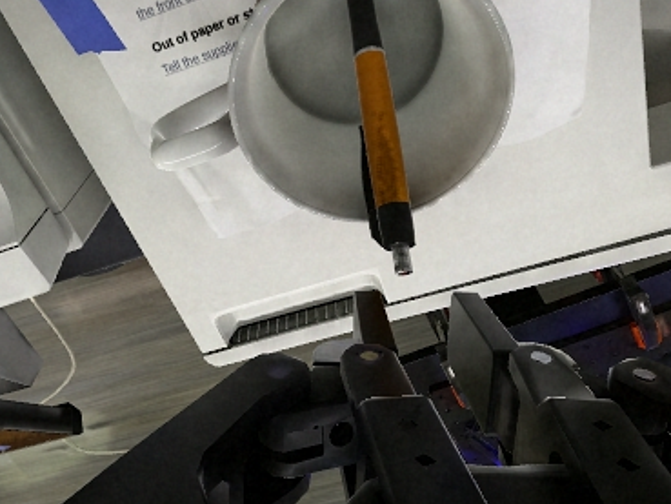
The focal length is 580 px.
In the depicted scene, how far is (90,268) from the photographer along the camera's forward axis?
1.764ft

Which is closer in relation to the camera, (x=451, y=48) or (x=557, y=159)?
(x=451, y=48)

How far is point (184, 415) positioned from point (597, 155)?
0.889 ft

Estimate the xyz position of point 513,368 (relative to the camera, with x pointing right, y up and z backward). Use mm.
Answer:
(36, -24, -124)

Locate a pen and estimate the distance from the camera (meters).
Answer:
(382, 181), 0.199 meters

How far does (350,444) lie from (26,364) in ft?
1.309

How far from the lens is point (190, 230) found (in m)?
0.318

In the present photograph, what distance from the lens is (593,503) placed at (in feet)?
0.273

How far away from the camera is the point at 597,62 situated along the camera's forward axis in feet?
0.910

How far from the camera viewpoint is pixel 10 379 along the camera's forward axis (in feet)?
1.376

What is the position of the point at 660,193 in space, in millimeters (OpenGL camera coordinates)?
(172, 32, -319)

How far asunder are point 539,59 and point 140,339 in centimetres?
156.7

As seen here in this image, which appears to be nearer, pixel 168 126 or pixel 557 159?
pixel 168 126

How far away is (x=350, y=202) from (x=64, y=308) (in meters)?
1.580

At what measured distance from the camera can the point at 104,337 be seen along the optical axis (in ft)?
5.405

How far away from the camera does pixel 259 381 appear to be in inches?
4.37

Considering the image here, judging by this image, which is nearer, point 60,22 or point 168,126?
point 168,126

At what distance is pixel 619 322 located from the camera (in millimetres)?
681
